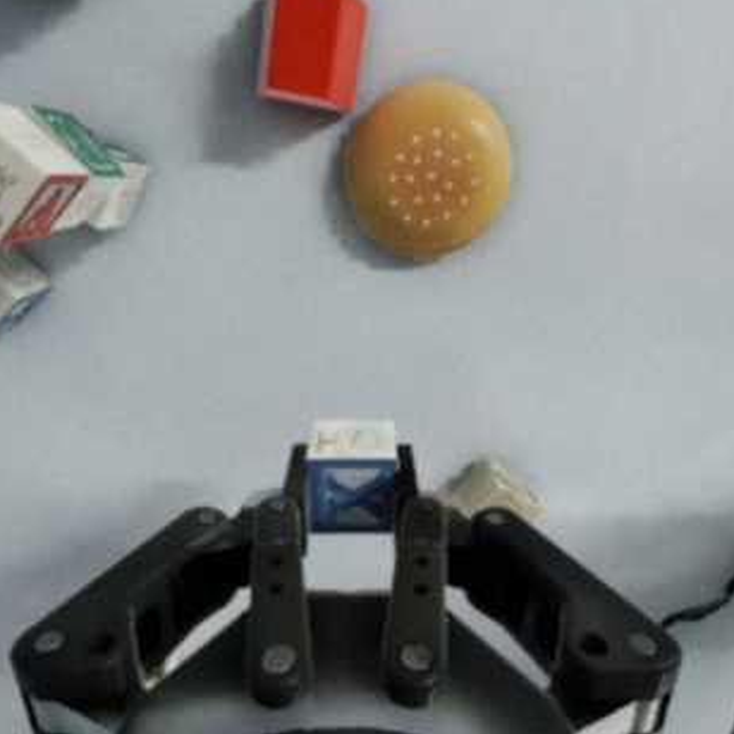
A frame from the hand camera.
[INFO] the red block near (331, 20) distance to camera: 20.8 cm
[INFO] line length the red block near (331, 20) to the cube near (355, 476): 16.4 cm
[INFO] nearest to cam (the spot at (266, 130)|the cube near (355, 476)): the cube near (355, 476)
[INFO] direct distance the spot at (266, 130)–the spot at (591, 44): 14.2 cm
